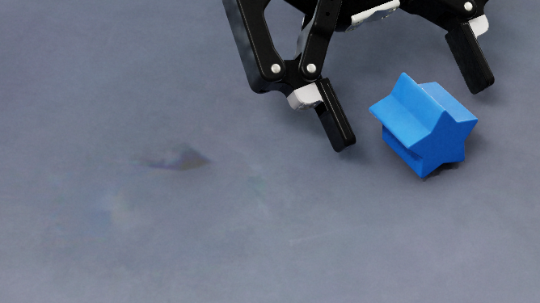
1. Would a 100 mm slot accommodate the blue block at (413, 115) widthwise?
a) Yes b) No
a
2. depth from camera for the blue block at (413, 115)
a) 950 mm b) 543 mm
b
